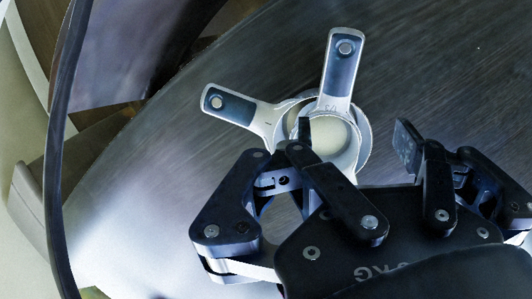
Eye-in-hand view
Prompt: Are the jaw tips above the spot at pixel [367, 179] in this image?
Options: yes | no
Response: yes

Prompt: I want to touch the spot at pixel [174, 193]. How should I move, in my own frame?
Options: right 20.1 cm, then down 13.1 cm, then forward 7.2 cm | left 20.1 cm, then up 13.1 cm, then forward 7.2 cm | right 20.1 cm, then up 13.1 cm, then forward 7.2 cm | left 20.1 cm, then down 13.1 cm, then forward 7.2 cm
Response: left 20.1 cm, then down 13.1 cm, then forward 7.2 cm

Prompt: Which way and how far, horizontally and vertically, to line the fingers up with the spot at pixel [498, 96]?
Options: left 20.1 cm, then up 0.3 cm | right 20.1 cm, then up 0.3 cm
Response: right 20.1 cm, then up 0.3 cm

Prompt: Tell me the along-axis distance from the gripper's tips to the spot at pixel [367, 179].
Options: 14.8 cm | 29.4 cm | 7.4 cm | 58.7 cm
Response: 7.4 cm

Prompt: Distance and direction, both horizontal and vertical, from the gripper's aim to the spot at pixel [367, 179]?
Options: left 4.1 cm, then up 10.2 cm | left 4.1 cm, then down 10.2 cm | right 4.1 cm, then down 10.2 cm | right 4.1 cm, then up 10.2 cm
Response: right 4.1 cm, then down 10.2 cm

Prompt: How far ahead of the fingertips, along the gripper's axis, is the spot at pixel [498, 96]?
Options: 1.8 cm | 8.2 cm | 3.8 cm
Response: 8.2 cm

